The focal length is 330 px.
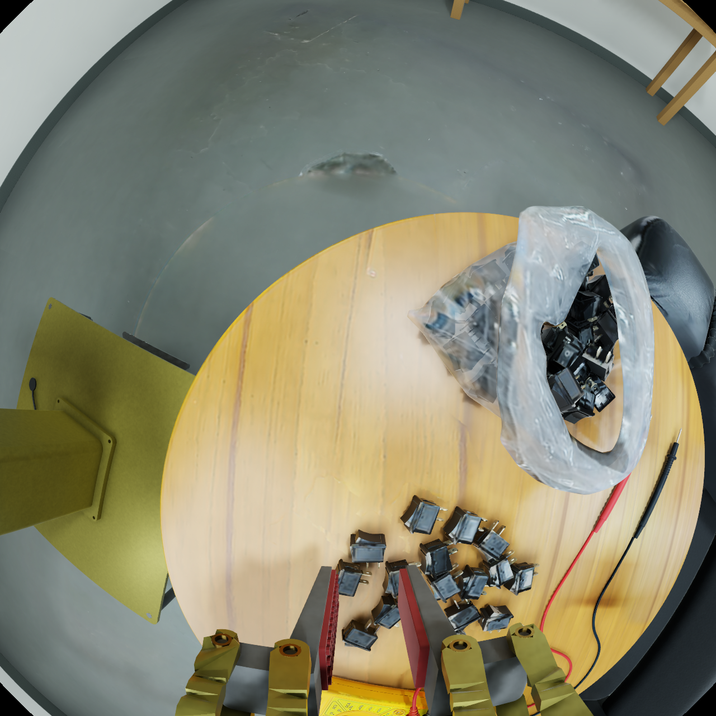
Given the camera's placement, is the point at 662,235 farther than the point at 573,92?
No

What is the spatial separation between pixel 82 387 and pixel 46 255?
86.6cm

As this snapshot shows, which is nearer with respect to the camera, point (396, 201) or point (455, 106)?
point (396, 201)

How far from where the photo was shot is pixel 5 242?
2.740 feet

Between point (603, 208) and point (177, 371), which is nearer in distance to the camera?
point (177, 371)

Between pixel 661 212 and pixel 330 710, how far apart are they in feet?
5.455

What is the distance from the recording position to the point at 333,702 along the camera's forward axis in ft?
0.470

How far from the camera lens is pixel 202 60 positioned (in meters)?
0.952

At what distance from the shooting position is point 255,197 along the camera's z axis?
0.829m

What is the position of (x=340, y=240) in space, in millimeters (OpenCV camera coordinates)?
(-45, -299, 808)

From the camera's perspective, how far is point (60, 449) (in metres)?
0.338

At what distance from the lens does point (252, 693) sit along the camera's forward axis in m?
0.056

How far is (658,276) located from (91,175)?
1594 mm

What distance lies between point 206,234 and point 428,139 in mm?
721

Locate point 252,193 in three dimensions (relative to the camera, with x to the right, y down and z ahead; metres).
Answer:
(-0.298, -0.464, 0.831)

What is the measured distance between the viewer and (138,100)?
0.923 metres

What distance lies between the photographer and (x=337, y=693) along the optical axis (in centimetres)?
14.6

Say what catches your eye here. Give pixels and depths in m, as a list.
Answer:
- clear plastic bag [604,302]: 0.184 m
- bagged switch [569,349]: 0.167 m
